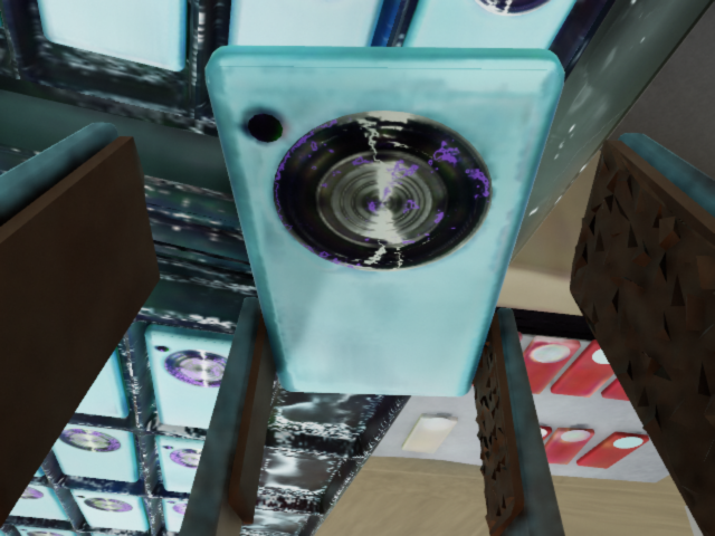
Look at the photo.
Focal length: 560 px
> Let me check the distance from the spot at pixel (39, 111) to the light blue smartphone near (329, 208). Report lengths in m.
0.228 m.
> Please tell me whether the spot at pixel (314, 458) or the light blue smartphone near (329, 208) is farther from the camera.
The spot at pixel (314, 458).
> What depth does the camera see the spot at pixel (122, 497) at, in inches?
18.1 in.
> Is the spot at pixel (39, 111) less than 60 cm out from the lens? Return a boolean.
True
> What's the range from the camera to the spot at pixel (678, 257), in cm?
5.9 cm.
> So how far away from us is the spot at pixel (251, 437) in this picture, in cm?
12.7 cm.
